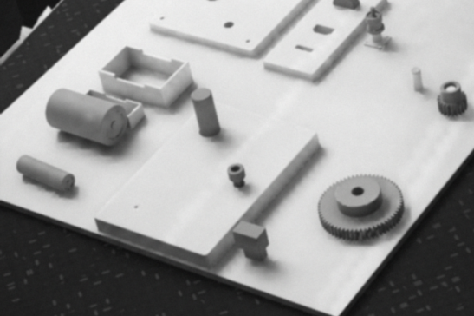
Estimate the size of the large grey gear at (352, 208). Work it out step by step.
Actual size ≈ 6.2 cm
Edge pixels: (319, 215), (402, 199)
Apparent size = sqrt((402 - 319)^2 + (215 - 199)^2) = 85 px
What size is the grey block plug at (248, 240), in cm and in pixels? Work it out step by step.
Actual size ≈ 2.6 cm
Edge pixels: (233, 235), (267, 246)
Apparent size = sqrt((267 - 233)^2 + (246 - 235)^2) = 36 px
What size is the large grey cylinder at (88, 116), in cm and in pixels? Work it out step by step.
Actual size ≈ 6.6 cm
Edge pixels: (46, 103), (125, 128)
Apparent size = sqrt((125 - 46)^2 + (128 - 103)^2) = 83 px
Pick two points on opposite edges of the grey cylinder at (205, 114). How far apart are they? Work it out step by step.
Actual size ≈ 4.0 cm
Edge pixels: (199, 88), (211, 136)
Apparent size = sqrt((211 - 199)^2 + (136 - 88)^2) = 49 px
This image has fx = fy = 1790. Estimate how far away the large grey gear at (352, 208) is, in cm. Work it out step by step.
Distance = focal length * actual size / apparent size = 1790 * 6.2 / 85 = 130.6 cm
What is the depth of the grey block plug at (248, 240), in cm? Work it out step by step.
Distance = focal length * actual size / apparent size = 1790 * 2.6 / 36 = 129.3 cm
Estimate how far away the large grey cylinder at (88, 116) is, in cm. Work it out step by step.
Distance = focal length * actual size / apparent size = 1790 * 6.6 / 83 = 142.3 cm
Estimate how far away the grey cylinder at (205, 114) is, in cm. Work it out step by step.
Distance = focal length * actual size / apparent size = 1790 * 4.0 / 49 = 146.1 cm
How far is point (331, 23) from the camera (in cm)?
147.8
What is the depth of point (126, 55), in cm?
148.2
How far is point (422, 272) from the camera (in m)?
1.26
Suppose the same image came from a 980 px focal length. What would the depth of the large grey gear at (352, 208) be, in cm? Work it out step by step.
Distance = focal length * actual size / apparent size = 980 * 6.2 / 85 = 71.5 cm
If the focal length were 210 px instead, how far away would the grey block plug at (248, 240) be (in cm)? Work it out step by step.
Distance = focal length * actual size / apparent size = 210 * 2.6 / 36 = 15.2 cm
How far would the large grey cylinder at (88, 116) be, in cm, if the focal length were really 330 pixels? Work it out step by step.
Distance = focal length * actual size / apparent size = 330 * 6.6 / 83 = 26.2 cm
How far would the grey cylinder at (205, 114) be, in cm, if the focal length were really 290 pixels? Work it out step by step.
Distance = focal length * actual size / apparent size = 290 * 4.0 / 49 = 23.7 cm
